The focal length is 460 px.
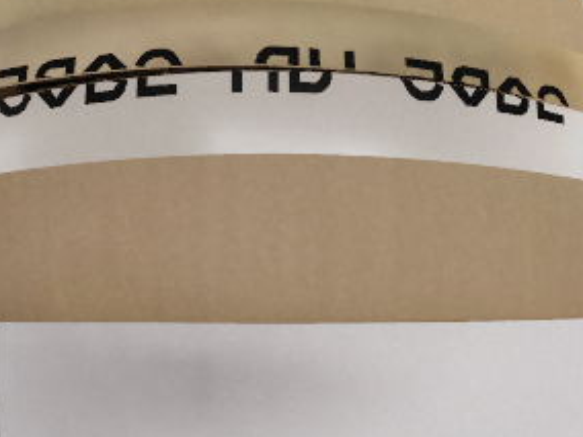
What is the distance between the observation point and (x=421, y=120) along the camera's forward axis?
0.427ft

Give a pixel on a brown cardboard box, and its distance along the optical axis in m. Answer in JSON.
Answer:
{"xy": [243, 46], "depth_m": 0.128}

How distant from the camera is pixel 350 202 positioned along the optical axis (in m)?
0.128

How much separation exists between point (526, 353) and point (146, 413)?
0.223 metres

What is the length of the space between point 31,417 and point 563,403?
1.087ft

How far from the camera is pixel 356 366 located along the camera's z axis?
0.232 metres

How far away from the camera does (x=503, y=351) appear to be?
239 millimetres

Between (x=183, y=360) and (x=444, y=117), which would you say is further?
(x=183, y=360)

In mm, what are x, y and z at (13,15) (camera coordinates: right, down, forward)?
(-88, -73, 123)

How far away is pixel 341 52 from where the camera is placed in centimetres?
13.1

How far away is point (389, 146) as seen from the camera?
0.129 meters

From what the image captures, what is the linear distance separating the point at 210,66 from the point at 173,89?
0.013m

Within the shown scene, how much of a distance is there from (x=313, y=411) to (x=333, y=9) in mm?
194

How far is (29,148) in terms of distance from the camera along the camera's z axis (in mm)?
122

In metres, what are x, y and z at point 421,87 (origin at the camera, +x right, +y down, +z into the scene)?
(0.039, -0.040, 0.131)

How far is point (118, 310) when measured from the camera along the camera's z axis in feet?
0.406

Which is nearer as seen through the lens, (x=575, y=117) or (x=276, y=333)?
(x=575, y=117)
